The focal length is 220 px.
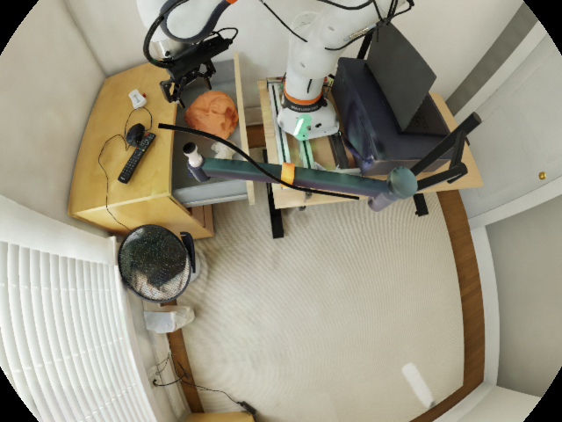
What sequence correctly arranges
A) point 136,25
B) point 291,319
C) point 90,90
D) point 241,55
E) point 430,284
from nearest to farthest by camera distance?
point 136,25 → point 90,90 → point 241,55 → point 291,319 → point 430,284

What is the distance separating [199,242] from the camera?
1.344 m

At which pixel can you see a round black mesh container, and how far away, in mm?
[160,292], 878 mm

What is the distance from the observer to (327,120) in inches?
27.21

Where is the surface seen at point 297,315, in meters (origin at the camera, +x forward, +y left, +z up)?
(1.252, -0.100, -0.638)

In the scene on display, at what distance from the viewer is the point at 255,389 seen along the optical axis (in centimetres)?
108.2

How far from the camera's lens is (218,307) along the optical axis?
1.234m

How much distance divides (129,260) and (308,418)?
1485 millimetres

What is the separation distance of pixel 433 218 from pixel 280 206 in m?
1.476

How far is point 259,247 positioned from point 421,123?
1.106m

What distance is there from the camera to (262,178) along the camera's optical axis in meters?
0.262

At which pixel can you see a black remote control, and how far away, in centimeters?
(133, 162), 63.7 centimeters

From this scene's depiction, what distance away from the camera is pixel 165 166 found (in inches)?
26.35

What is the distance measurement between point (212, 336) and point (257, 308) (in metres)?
0.350

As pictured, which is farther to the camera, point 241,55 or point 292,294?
point 292,294

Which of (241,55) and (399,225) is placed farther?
(399,225)

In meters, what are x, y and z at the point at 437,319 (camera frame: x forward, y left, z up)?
(1.266, -1.213, -0.839)

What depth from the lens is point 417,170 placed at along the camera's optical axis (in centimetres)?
58.4

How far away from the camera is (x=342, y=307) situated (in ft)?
4.199

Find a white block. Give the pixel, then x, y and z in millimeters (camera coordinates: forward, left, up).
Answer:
[177,316], at (963, 530, -539)
